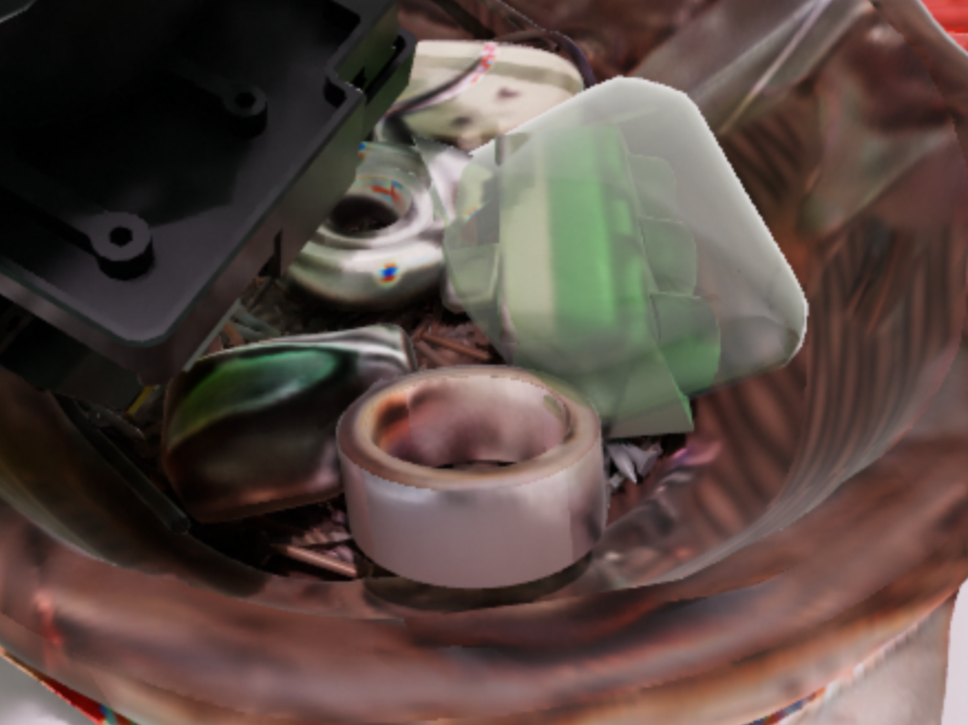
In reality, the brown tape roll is 0.04 m wide.
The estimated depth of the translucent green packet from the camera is 0.17 m.
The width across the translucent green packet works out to 0.05 m.
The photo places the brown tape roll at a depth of 0.18 m.
